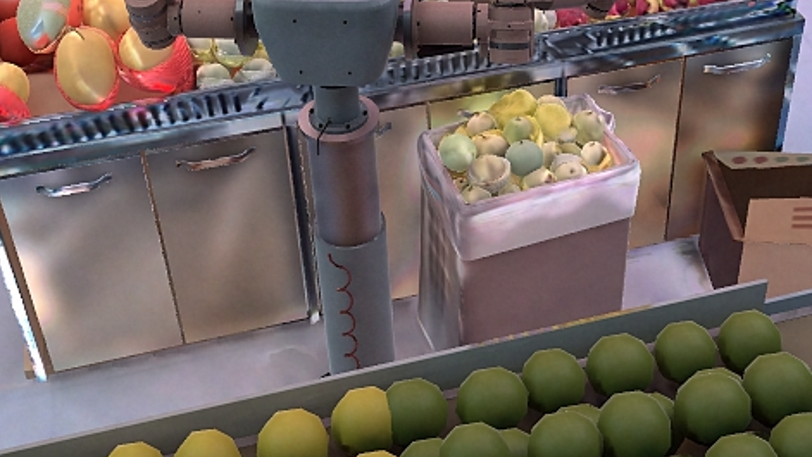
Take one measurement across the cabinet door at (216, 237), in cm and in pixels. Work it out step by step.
True span ≈ 36.9 cm
Opposite edges: (165, 247), (296, 223)
Span in the image = √((296 − 165)² + (247 − 223)²) = 133 px
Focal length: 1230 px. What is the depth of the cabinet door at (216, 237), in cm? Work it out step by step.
Distance from the camera = focal length × true span ÷ span in the image = 1230 × 36.9 ÷ 133 = 341.3 cm
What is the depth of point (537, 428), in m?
2.206
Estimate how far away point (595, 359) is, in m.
2.460
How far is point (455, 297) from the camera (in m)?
3.372
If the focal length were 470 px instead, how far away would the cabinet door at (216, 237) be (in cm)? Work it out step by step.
Distance from the camera = focal length × true span ÷ span in the image = 470 × 36.9 ÷ 133 = 130.4 cm
